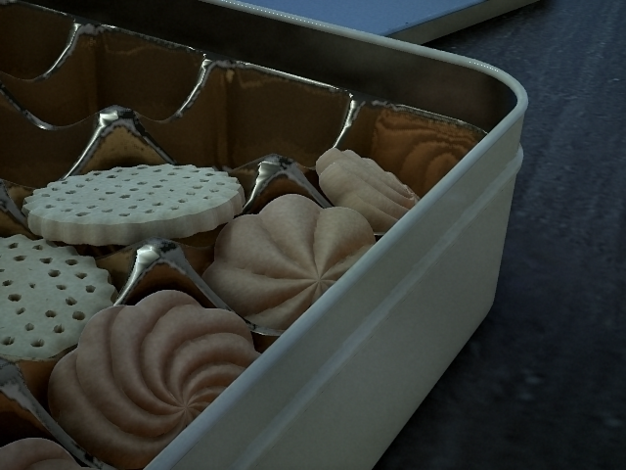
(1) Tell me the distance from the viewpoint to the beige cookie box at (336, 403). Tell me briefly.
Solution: Around 17.7 cm.
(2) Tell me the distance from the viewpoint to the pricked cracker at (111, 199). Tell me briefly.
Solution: Around 22.3 cm.
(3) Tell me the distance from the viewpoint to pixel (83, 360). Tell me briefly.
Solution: Around 18.0 cm.
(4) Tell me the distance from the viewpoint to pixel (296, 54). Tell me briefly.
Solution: Around 27.7 cm.
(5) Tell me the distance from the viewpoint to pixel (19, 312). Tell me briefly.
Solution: Around 19.4 cm.
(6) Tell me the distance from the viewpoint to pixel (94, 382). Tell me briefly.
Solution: Around 17.8 cm.
